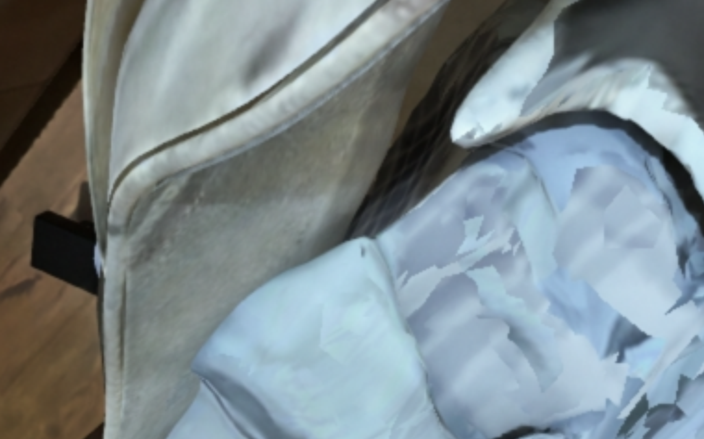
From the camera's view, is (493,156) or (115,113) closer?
(115,113)

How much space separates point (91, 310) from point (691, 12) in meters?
1.189

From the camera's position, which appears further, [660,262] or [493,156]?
[660,262]

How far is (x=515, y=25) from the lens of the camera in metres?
0.253

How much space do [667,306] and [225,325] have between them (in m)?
0.109

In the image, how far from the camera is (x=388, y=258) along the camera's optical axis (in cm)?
18.3

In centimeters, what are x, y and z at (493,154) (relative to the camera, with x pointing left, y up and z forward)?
(-3.1, 1.4, 18.8)

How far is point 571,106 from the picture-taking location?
18.4cm

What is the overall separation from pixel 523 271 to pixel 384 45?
0.114m

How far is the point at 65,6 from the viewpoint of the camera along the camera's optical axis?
0.909 metres

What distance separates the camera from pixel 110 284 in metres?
0.143

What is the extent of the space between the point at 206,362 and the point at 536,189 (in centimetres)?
8.1

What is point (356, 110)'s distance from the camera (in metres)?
0.164

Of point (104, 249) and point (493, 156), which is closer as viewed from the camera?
point (104, 249)

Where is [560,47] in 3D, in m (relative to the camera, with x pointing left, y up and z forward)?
(-0.041, 0.034, 0.169)

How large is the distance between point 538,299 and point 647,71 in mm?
57

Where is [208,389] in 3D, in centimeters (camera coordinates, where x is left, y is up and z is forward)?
(3.2, -3.8, 19.1)

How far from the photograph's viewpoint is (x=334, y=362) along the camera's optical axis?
6.81 inches

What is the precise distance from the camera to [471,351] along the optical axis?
0.203 meters

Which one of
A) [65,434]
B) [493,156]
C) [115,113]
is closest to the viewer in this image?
[115,113]

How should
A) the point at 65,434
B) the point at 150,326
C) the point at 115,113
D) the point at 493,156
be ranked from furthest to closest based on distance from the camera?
the point at 65,434, the point at 493,156, the point at 150,326, the point at 115,113

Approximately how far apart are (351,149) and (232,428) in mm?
71

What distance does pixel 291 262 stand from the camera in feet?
0.581
